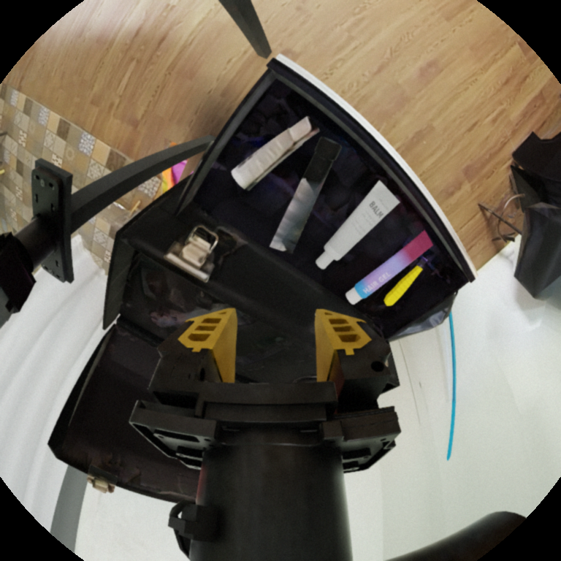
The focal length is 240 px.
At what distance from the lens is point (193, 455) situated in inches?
3.02

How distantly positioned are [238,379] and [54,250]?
0.397m

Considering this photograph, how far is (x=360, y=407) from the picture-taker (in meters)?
0.090

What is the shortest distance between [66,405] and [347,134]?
0.483 meters

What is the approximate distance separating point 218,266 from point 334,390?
0.653ft

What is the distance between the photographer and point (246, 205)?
0.293 meters

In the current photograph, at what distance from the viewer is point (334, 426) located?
63 mm

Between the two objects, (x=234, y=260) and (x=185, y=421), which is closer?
(x=185, y=421)

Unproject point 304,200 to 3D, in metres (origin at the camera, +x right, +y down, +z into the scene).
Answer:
(0.029, -0.095, 0.268)

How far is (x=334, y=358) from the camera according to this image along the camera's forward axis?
99 millimetres

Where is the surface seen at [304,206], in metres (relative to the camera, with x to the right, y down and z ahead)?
(0.030, -0.090, 0.274)

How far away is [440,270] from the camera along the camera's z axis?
336 millimetres

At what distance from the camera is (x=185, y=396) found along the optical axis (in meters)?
0.079

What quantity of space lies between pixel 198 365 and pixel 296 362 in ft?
1.109

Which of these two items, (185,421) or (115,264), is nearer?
(185,421)

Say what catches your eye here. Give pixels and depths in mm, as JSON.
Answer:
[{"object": "yellow handled blade", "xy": [389, 296], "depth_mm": 367}, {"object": "white balm tube", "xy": [366, 216], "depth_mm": 278}, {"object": "small tube", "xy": [257, 170], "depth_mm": 240}, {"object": "grey tube", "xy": [283, 234], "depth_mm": 311}]

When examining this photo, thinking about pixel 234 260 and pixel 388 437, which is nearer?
pixel 388 437

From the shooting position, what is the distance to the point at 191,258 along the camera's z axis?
7.99 inches
